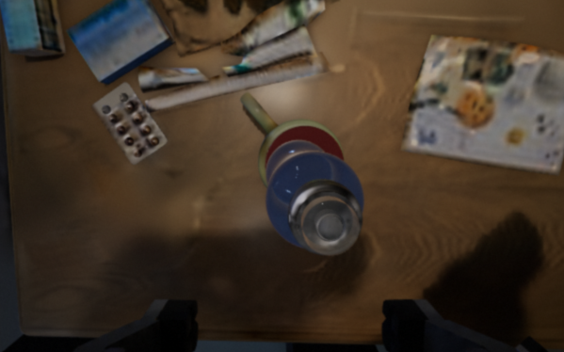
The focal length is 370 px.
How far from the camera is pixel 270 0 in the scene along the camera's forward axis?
470mm

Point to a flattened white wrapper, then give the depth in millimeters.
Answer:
(266,24), 472 millimeters

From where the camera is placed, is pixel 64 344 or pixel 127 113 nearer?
pixel 127 113

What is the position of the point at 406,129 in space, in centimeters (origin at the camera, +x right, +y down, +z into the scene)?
(16.6, -6.2, 50.4)

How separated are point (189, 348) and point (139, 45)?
424 millimetres

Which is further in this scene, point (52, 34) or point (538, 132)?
point (538, 132)

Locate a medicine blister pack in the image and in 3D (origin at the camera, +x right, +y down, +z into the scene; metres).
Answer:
[128, 109], at (-0.202, -0.087, 0.488)

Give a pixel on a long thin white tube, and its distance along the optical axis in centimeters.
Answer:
[297,71], 48.7 centimeters

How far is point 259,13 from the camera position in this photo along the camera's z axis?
47.2cm

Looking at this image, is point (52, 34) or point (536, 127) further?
point (536, 127)

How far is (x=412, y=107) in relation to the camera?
1.640 feet

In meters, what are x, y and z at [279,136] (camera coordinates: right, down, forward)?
(-0.003, -0.045, 0.418)

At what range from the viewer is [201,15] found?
18.10 inches

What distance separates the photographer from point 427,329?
11.7 centimetres

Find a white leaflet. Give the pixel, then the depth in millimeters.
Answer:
[518, 125], 506 millimeters

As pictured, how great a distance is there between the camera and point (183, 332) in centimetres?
11.8

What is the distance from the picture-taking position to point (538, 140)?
0.509 m

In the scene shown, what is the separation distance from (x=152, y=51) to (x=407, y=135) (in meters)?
0.348

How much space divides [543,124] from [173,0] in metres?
0.501

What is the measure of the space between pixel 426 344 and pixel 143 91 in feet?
1.517

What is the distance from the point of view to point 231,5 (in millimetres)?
465
